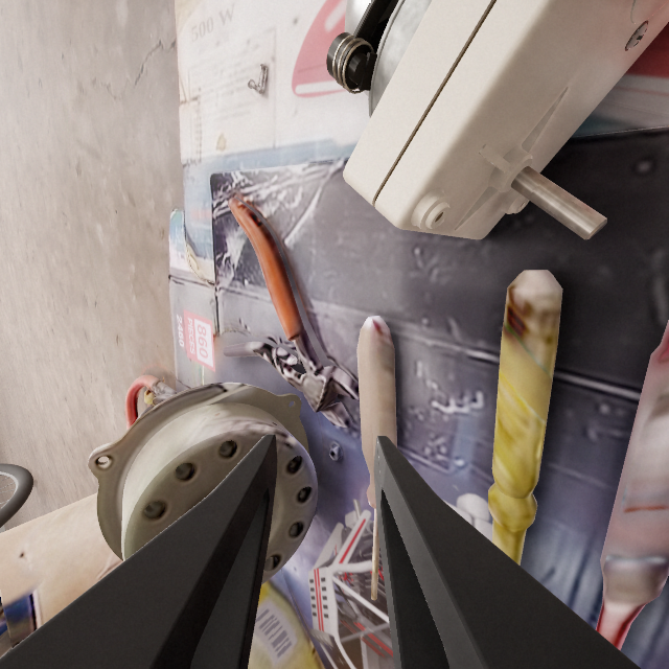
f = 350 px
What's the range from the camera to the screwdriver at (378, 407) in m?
From the lens, the screwdriver at (378, 407) is about 0.14 metres away.
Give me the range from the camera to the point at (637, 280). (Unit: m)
The z-distance from the camera to the point at (637, 280) is 0.09 metres.
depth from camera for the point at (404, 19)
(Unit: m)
The point at (404, 19) sits 0.07 metres from the camera.
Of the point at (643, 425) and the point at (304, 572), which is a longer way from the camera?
Of the point at (643, 425) and the point at (304, 572), the one with the larger depth is the point at (304, 572).
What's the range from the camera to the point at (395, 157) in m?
The estimated depth of the point at (395, 157) from the camera is 0.07 metres.
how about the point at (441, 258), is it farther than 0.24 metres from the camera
Nope
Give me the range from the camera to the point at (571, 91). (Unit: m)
The distance from the camera to the point at (571, 91) is 0.07 metres.
